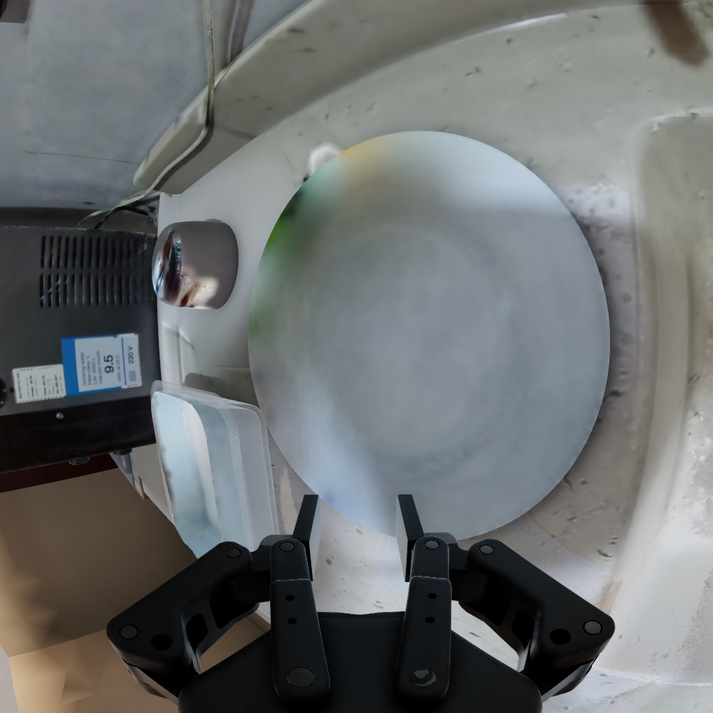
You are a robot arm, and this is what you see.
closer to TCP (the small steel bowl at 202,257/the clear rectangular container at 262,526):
clear rectangular container
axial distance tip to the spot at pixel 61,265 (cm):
18.8
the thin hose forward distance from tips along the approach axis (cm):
1.1
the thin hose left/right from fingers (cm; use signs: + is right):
-9.0
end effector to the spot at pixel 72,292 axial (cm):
19.9
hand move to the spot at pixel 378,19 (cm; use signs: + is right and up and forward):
+1.3, +27.8, +2.9
